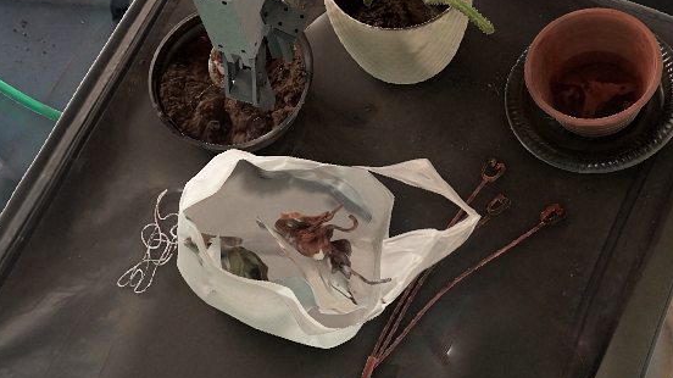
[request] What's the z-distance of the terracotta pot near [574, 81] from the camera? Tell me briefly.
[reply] Roughly 1.131m.
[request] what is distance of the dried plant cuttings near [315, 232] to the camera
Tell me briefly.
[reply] The camera is 1.027m from the dried plant cuttings near [315, 232].
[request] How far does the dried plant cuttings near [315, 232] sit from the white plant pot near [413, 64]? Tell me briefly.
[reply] I get 0.209m.
